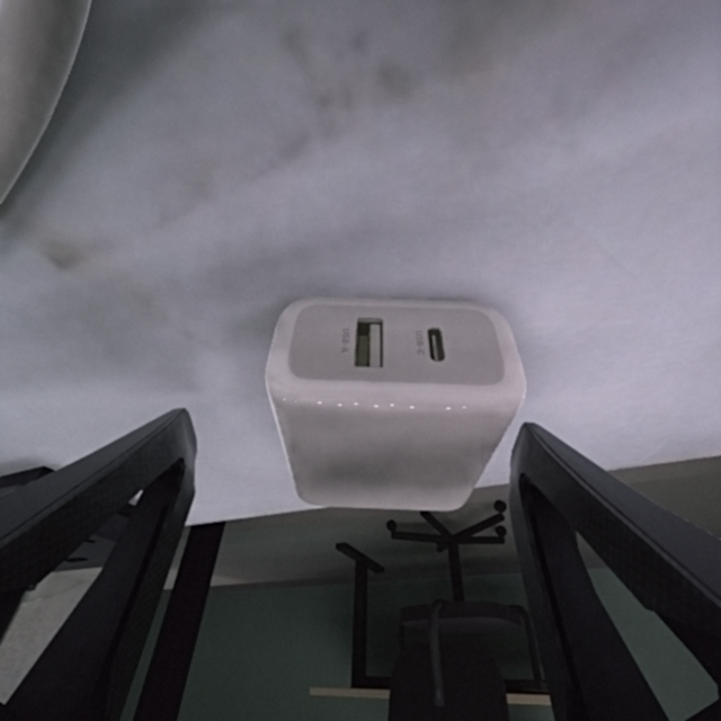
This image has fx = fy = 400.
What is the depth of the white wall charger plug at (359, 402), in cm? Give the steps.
True size ≈ 4.2 cm
Endpoints: (270, 400), (519, 408)
Apparent size = √((519 - 270)² + (408 - 400)²) = 249 px
Distance from the camera = focal length · true size / apparent size = 400 · 4.2 / 249 = 6.7 cm
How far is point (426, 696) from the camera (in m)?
1.478
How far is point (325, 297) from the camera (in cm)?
8.3
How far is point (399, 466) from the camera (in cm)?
8.3
